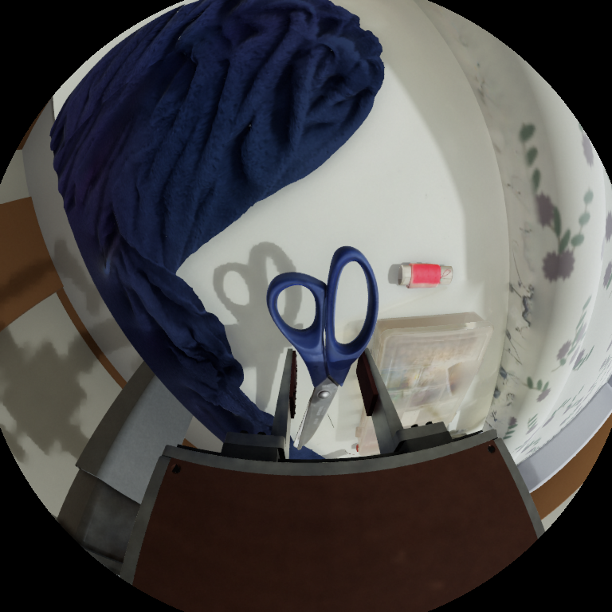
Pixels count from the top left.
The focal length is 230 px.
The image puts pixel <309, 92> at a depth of 9.1 cm.
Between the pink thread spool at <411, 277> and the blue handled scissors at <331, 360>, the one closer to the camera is the blue handled scissors.
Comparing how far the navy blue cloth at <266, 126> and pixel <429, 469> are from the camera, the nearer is pixel <429, 469>.
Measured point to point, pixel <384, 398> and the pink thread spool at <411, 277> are 10.4 cm apart.
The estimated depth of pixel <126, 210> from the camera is 12.2 cm.
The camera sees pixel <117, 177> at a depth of 10.8 cm.
